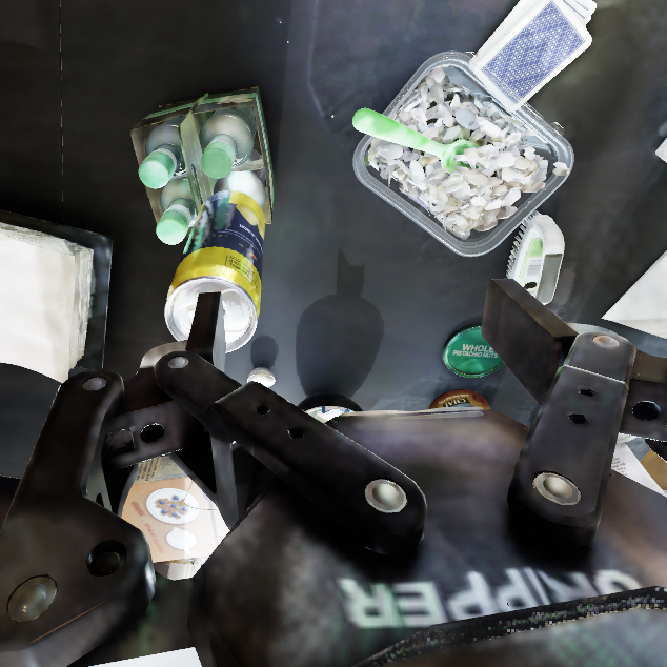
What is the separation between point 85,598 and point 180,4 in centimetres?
51.4

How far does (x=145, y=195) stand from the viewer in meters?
0.53

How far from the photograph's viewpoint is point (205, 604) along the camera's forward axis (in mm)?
69

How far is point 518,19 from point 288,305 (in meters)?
0.39

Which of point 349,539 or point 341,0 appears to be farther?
point 341,0

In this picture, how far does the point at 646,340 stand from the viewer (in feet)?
2.32

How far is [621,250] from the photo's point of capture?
624 mm

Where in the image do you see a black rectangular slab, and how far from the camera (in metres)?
(88, 241), 0.513 metres

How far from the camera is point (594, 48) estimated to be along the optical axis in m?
0.48

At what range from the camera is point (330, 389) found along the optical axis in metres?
0.72

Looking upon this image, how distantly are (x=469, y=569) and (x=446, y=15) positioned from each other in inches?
20.26

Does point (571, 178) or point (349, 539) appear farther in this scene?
point (571, 178)

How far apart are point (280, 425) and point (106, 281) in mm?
536

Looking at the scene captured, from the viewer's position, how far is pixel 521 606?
0.07 metres

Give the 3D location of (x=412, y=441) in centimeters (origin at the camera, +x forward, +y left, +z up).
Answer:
(9.7, -1.3, -1.9)

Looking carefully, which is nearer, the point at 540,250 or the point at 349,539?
the point at 349,539

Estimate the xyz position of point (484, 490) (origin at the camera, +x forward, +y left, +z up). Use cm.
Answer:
(8.7, -2.3, -2.4)

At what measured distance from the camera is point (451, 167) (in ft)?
1.66
